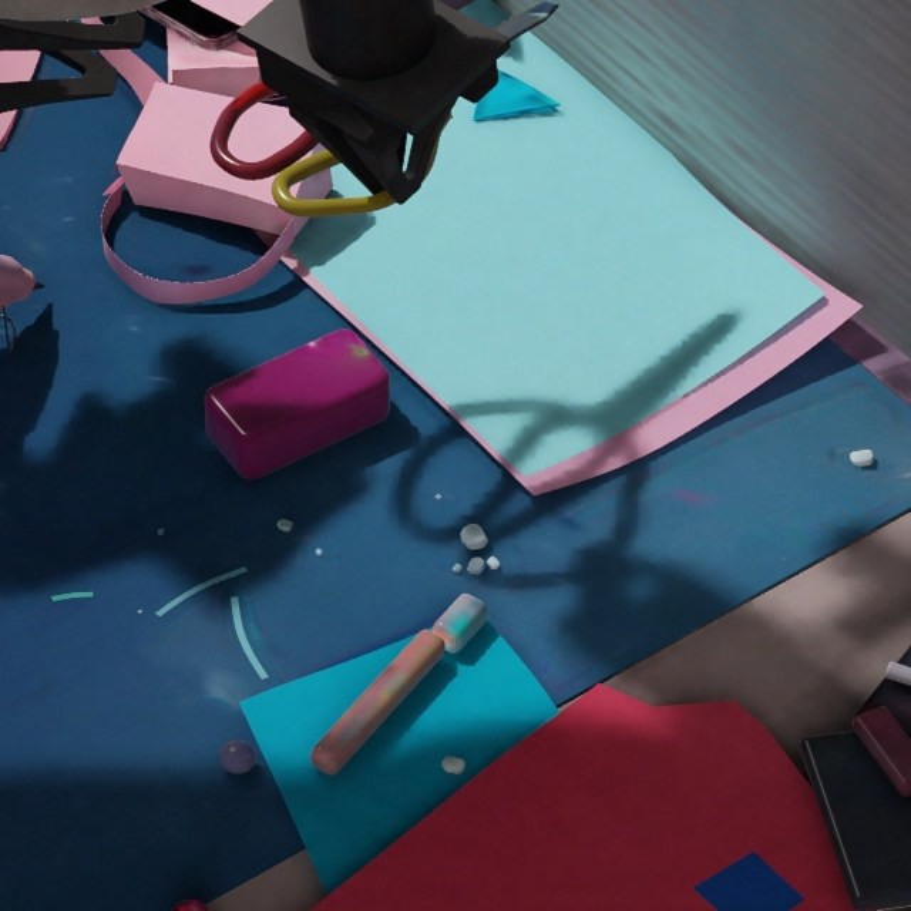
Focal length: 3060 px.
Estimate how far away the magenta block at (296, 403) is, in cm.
150.5
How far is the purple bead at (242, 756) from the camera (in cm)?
131.1
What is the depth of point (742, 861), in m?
1.328
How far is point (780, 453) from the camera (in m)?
1.515
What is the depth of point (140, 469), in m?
1.496
